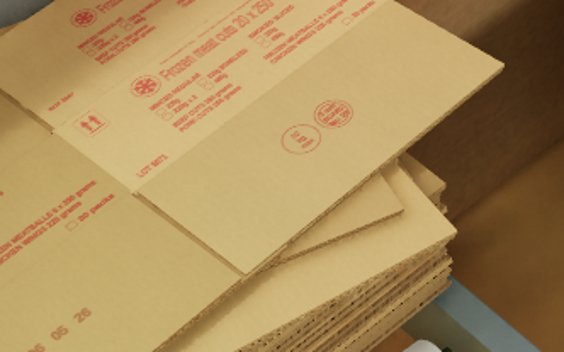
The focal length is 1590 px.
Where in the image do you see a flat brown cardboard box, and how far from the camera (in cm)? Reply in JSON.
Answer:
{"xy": [84, 242], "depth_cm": 122.2}

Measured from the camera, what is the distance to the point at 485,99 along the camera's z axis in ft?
7.474

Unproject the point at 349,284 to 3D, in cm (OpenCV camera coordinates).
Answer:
(5.0, 8.1, 118.0)

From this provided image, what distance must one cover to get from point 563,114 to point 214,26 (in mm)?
1201

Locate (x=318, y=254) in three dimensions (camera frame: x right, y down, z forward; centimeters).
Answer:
(2.8, 5.9, 120.3)

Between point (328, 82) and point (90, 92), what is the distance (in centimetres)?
19.9

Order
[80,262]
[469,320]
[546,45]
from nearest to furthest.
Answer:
[80,262] → [469,320] → [546,45]

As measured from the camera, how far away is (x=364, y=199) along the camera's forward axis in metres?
1.224

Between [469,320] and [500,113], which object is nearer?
[469,320]

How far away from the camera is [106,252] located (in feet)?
3.978

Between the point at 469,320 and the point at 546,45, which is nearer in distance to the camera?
the point at 469,320

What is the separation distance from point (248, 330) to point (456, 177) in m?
1.225

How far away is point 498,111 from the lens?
232.3 centimetres

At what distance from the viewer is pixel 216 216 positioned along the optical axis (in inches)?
48.13

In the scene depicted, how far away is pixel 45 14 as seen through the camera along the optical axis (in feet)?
4.624

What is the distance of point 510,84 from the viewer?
2302 mm

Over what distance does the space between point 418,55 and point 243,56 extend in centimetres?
14.7

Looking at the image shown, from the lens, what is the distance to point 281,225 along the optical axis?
3.964 feet
